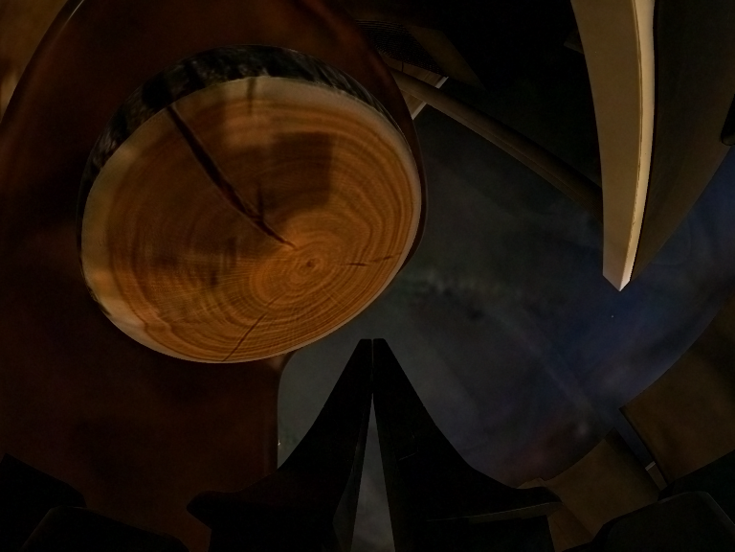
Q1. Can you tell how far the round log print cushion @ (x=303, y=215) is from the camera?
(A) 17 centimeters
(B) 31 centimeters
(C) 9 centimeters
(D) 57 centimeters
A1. B

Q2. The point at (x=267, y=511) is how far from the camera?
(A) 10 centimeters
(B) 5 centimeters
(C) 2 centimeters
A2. B

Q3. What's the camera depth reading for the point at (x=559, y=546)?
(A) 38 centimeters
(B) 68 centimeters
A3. A

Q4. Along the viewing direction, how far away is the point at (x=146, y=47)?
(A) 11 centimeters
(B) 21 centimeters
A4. B

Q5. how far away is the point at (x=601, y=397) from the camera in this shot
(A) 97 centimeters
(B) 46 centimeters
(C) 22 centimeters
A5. B

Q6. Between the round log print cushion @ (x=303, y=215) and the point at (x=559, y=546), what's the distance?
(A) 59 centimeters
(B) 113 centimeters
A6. A

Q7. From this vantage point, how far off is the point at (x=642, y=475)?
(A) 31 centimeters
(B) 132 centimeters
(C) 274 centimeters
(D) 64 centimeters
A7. A

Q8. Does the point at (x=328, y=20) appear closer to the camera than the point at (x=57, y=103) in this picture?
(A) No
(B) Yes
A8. A

